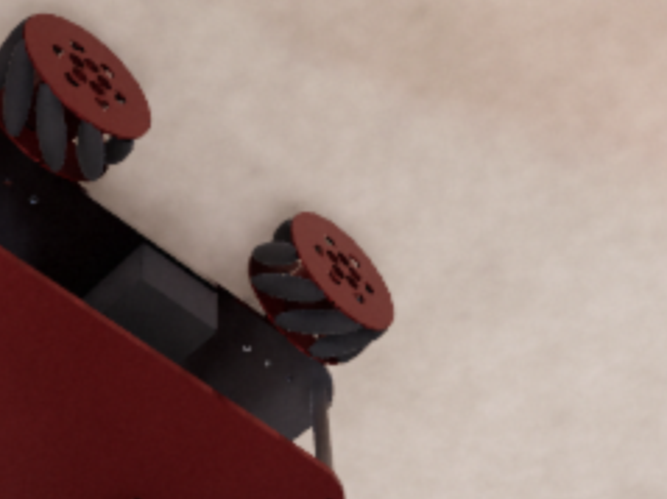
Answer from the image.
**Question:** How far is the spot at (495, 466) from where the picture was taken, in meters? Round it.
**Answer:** ~1.89m

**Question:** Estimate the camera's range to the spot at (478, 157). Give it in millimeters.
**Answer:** ~1570mm

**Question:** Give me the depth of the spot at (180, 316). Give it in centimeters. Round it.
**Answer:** ~140cm

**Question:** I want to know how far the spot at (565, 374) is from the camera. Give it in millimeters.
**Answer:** ~1789mm

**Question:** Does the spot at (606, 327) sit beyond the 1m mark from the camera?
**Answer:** Yep

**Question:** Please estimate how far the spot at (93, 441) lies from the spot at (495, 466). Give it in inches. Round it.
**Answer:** ~29in

